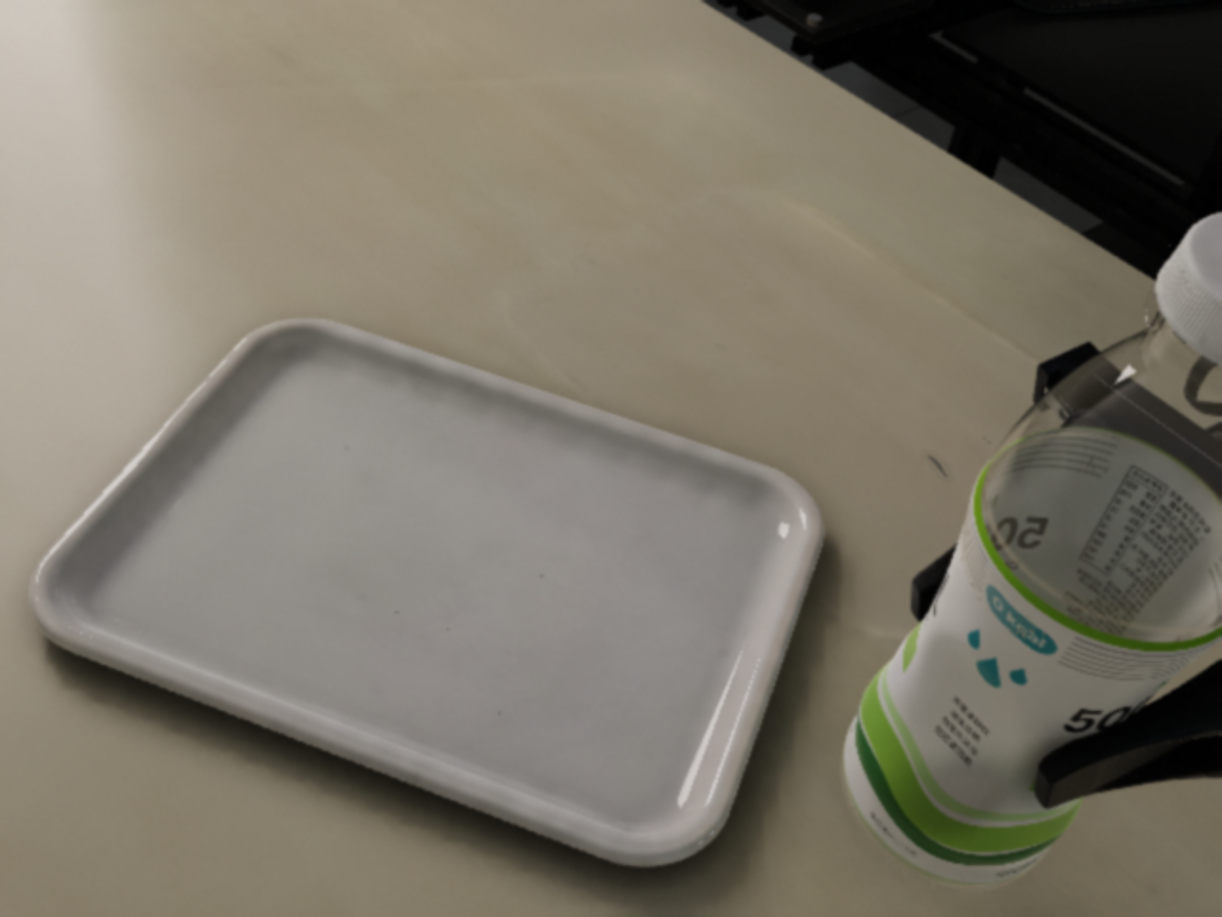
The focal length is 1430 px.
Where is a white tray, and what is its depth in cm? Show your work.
Position in the image: (461, 575)
Edges: (126, 465), (771, 692)
Apparent span = √((771 − 126)² + (692 − 465)²) = 684 px
Physical span ≈ 26.0 cm
Distance from the camera = focal length × physical span / apparent span = 1430 × 26.0 / 684 = 54.4 cm
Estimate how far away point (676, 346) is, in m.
0.664
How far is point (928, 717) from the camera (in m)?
0.409
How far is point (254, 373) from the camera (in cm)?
60.6
